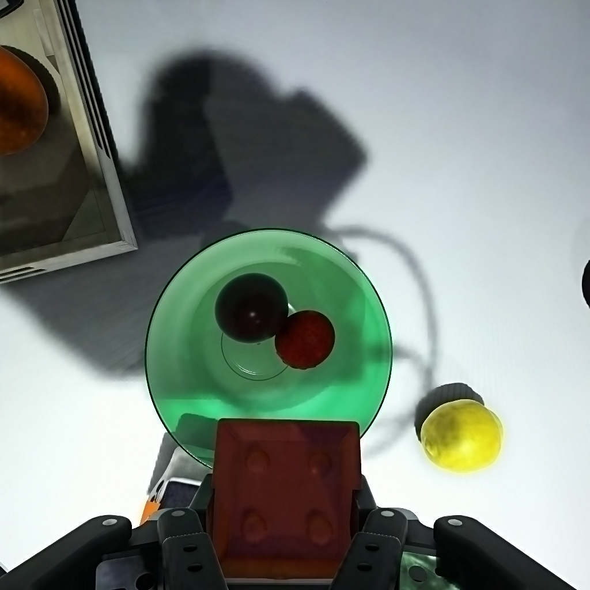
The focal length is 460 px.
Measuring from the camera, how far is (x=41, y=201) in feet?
1.10

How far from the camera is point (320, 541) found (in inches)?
6.24

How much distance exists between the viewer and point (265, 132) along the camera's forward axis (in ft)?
1.19

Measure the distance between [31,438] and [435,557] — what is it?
31.3 cm

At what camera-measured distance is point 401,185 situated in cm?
37.9

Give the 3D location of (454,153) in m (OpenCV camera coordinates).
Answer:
(0.134, -0.119, 0.386)

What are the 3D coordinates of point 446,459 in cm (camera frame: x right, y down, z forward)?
(11.0, 11.9, 33.4)

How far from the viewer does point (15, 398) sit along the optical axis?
33.6cm

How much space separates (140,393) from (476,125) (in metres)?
0.35

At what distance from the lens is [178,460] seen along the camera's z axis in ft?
1.01

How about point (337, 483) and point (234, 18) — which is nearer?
point (337, 483)

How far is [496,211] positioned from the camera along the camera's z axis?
0.39 metres

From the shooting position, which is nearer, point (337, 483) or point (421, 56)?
point (337, 483)

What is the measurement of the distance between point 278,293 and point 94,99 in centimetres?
19.8

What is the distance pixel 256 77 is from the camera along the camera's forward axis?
36.3cm

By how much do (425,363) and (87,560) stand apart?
1.009 feet
